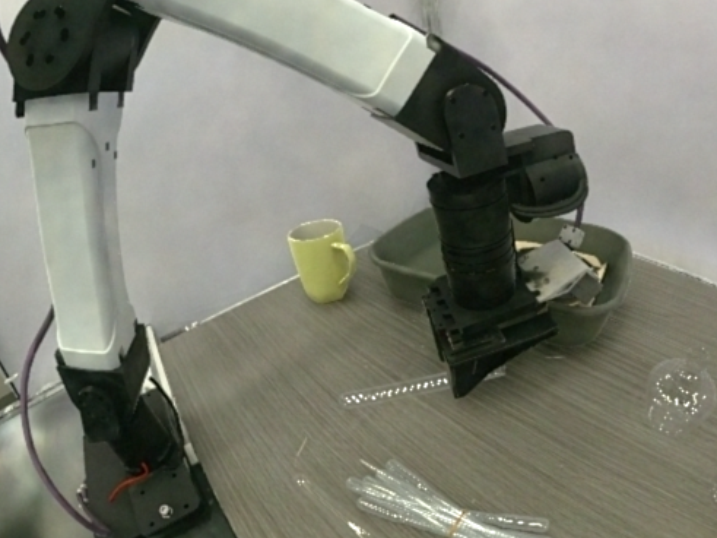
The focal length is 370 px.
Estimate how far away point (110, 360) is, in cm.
22.2
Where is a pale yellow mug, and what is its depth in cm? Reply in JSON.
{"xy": [316, 249], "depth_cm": 49.6}
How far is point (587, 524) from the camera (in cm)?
22.7
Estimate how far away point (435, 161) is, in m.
0.248
